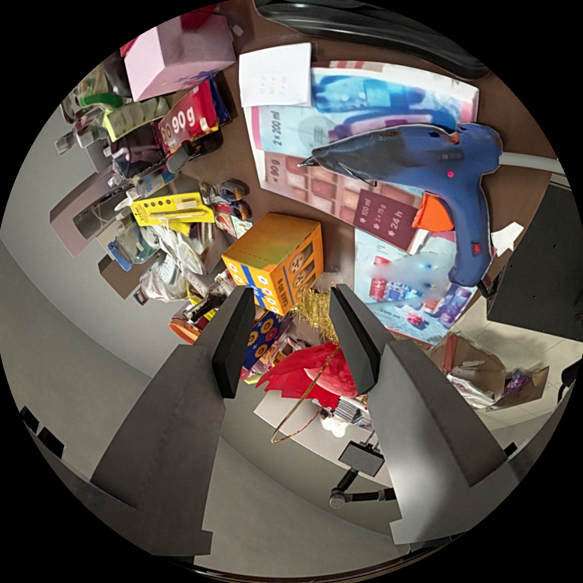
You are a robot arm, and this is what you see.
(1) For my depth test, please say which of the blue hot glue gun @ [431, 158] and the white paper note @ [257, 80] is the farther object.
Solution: the white paper note
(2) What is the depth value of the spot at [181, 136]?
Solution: approx. 22.7 cm
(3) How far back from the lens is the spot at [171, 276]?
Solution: approx. 50.5 cm
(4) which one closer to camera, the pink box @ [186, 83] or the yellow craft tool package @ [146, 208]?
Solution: the pink box
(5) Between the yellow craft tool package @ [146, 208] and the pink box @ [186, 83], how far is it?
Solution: approx. 28.6 cm
